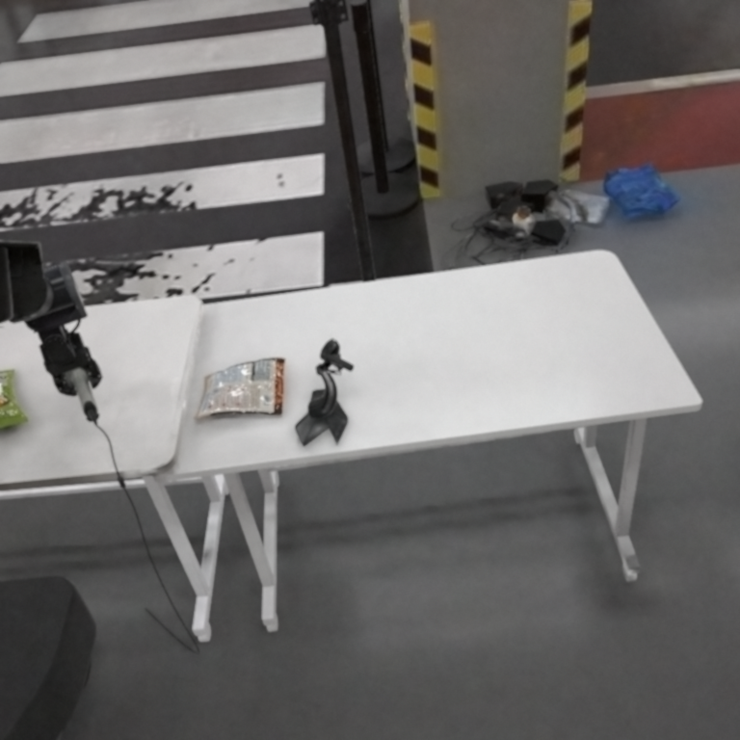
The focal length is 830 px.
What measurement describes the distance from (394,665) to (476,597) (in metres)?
0.295

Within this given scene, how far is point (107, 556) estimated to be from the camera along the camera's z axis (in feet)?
8.307

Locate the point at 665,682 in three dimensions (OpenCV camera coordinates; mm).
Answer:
(729, 772, 2059)

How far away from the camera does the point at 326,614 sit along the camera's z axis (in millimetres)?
2303

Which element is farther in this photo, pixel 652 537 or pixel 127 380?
pixel 652 537

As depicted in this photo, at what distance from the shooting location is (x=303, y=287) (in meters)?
3.438

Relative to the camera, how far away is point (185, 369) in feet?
6.457

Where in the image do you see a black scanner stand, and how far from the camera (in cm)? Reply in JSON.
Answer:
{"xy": [312, 423], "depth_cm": 181.7}

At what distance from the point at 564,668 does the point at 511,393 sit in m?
0.774

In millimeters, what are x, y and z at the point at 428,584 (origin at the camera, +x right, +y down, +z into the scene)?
(163, 601, 2338)

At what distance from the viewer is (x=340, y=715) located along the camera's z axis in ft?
6.849

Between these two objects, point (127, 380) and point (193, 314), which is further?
point (193, 314)

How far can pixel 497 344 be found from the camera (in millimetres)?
1973

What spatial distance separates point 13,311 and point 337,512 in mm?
1445

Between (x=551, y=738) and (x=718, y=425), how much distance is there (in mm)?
1177

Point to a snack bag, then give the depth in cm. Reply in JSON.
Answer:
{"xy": [247, 397], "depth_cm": 188.7}

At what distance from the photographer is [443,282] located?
2.174m

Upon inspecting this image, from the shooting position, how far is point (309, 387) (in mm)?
1936
